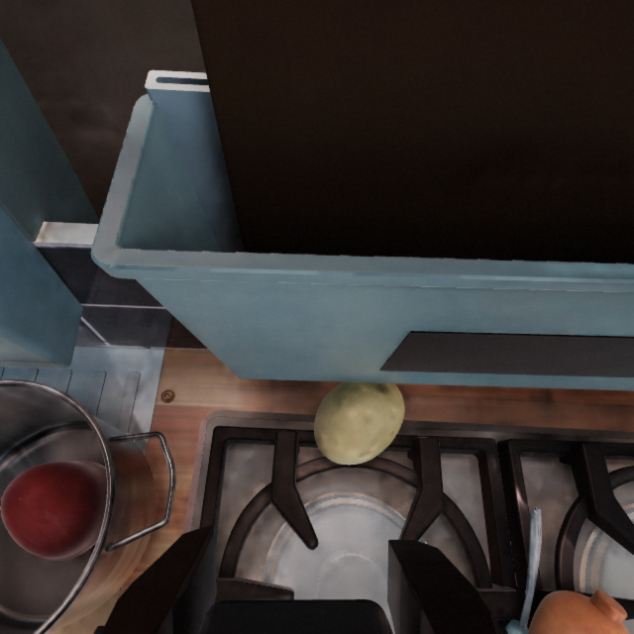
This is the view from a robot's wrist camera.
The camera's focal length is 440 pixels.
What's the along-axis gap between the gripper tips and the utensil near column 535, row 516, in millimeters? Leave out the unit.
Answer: 34
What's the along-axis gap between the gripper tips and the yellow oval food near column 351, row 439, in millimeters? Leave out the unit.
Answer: 43
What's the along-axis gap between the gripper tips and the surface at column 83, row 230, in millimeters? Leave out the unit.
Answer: 35
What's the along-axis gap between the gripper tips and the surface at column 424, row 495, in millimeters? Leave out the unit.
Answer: 52
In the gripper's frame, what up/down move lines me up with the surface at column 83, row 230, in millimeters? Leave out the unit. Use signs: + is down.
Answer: -103
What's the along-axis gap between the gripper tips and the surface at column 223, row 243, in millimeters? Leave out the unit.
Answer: 21
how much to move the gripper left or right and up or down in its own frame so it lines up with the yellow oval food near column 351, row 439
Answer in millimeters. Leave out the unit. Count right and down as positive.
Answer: 17, -22
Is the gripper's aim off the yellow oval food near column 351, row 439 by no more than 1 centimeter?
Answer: no
